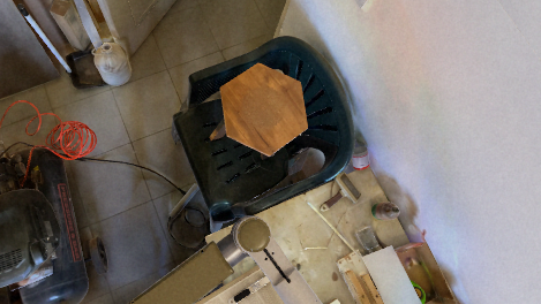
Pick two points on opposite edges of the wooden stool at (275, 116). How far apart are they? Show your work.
True size ~ 27.2 cm
Edges: (220, 96), (307, 128)
Size in pixels = sqrt((307 - 220)**2 + (128 - 96)**2) = 93 px
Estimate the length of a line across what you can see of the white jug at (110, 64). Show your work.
True size ~ 16.6 cm
Edges: (98, 71), (127, 56)
Size in pixels = sqrt((127 - 98)**2 + (71 - 56)**2) = 33 px
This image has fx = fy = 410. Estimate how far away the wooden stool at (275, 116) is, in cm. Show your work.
Depth = focal length * true size / size in pixels = 410 * 27.2 / 93 = 119.9 cm
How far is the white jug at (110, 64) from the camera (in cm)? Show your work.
Depth = focal length * true size / size in pixels = 410 * 16.6 / 33 = 206.2 cm
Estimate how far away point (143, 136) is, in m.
2.133
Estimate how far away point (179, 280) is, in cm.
75.9
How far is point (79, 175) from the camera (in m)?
2.054
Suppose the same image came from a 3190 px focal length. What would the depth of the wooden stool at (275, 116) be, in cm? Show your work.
Depth = focal length * true size / size in pixels = 3190 * 27.2 / 93 = 933.0 cm
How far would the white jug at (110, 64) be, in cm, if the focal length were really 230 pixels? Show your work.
Depth = focal length * true size / size in pixels = 230 * 16.6 / 33 = 115.7 cm
